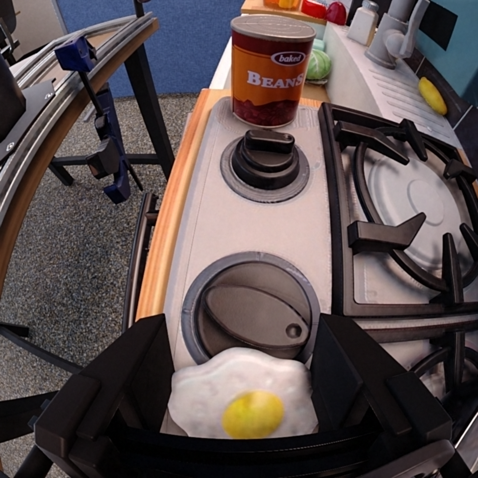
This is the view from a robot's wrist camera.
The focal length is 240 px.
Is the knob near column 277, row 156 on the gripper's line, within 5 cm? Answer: No.
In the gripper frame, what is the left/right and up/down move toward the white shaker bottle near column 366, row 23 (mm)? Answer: Shift 186 mm to the right and 317 mm up.
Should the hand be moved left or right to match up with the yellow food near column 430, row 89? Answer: That's right.
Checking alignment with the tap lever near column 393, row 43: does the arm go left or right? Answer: Right.
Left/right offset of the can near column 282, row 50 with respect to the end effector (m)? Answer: 0.019 m to the right.
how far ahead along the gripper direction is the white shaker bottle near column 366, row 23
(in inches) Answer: Roughly 8.2 in ahead of the tips.
